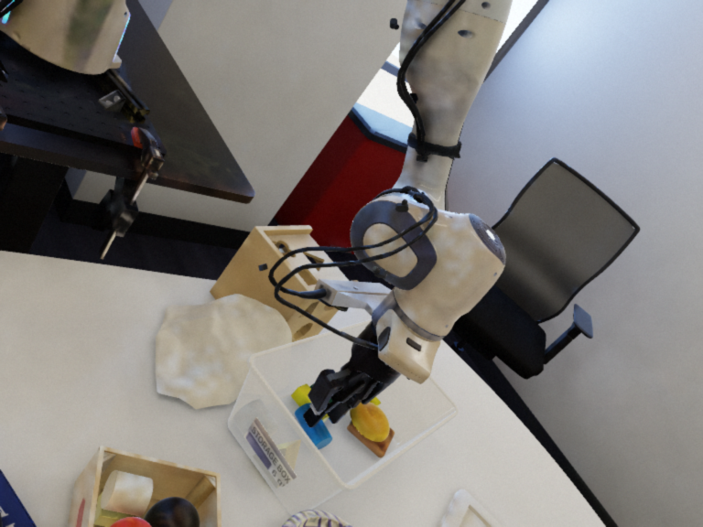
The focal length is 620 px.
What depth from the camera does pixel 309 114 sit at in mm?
2292

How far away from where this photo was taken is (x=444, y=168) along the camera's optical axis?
802mm

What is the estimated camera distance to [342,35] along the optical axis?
2.107 metres

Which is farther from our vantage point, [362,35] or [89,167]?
[362,35]

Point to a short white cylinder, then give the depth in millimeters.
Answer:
[115, 496], 592 millimeters

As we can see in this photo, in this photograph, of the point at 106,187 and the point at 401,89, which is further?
the point at 106,187

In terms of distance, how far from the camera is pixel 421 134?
0.780m

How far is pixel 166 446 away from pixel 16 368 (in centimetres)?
18.7

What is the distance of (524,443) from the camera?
4.135ft

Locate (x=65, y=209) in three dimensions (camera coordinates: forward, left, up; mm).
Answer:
(2073, 951, 178)

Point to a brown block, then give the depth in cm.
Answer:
(376, 448), 94.0 cm

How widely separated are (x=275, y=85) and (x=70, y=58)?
1346 millimetres

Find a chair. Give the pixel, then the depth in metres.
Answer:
(549, 256), 2.593 metres

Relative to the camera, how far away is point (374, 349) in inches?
30.52

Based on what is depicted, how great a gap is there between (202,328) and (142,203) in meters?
1.477

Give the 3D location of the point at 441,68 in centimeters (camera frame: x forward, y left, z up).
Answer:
(65.7, -9.5, 20.6)

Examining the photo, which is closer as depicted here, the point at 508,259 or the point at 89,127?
the point at 89,127

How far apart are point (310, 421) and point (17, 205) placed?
20.47 inches

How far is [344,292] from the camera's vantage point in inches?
30.90

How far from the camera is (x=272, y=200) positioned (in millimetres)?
2527

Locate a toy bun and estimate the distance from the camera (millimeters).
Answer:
(365, 419), 940 millimeters
